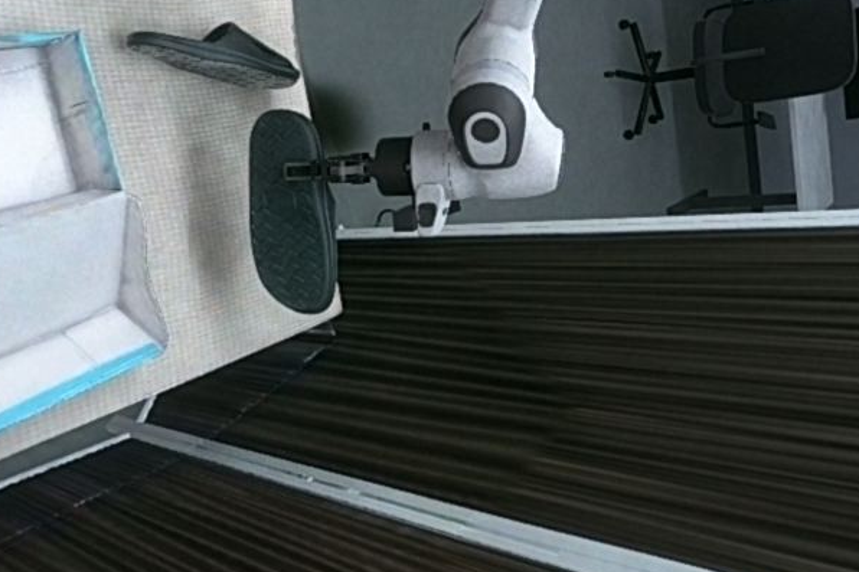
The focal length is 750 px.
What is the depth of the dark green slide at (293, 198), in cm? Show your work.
Real span ≈ 26.5 cm
Endpoints: (293, 110), (293, 311)
Apparent span = 311 - 110 = 201 px
Distance from the camera = focal length · real span / apparent span = 750 · 26.5 / 201 = 98.9 cm
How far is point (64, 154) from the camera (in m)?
0.954
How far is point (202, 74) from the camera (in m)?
1.104
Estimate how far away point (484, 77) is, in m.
0.807
